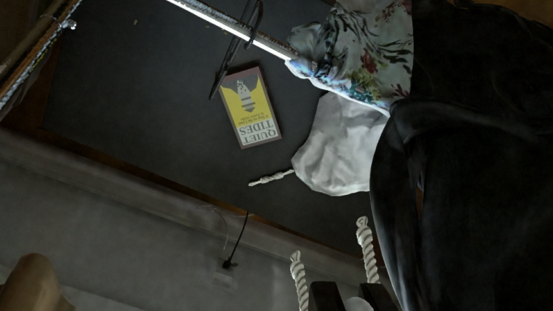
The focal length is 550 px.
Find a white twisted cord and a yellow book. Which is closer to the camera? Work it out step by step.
White twisted cord: at (364, 241), depth ≈ 56.5 cm
Yellow book: at (254, 103), depth ≈ 125.8 cm
Compare the depths: 56.5 < 125.8
Closer: white twisted cord
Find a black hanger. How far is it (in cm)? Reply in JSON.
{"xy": [214, 88], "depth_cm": 97.3}
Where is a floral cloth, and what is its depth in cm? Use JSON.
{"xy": [372, 48], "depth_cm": 84.8}
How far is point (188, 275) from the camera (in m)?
1.784
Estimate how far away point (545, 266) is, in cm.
60.9
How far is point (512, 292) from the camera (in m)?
0.607
